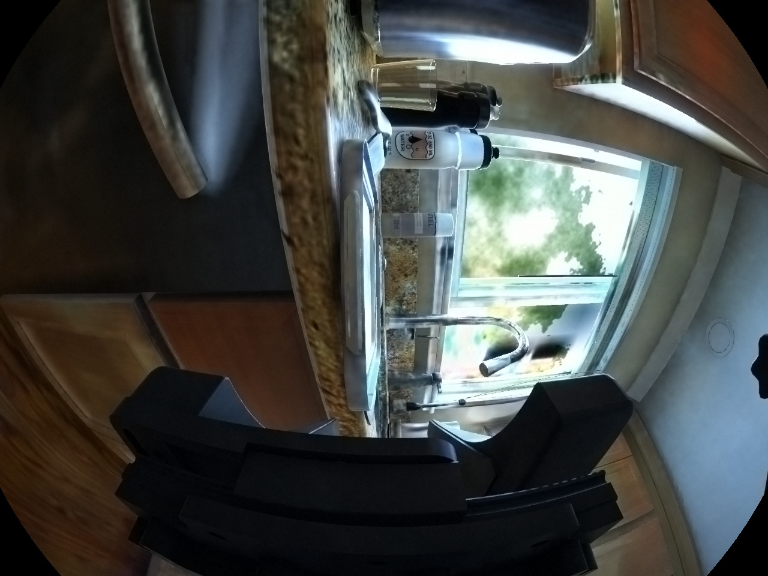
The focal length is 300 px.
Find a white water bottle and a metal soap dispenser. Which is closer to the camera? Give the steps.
White water bottle: at (417, 144), depth ≈ 48.0 cm
Metal soap dispenser: at (396, 378), depth ≈ 103.4 cm
Compare the depths: 48.0 < 103.4
Answer: white water bottle
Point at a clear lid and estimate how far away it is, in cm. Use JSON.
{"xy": [355, 275], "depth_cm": 12.6}
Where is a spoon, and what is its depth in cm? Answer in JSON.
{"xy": [369, 92], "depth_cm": 22.0}
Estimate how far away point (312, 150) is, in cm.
12.2
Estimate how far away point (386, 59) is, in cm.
56.4
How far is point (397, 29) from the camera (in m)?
0.159
